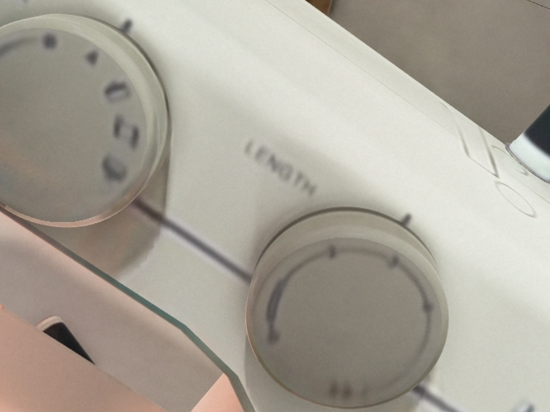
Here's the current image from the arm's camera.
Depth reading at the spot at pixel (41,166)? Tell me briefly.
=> About 145 mm from the camera.
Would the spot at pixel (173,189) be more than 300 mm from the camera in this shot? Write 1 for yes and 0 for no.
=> 0
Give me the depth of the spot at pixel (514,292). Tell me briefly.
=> Looks like 163 mm.
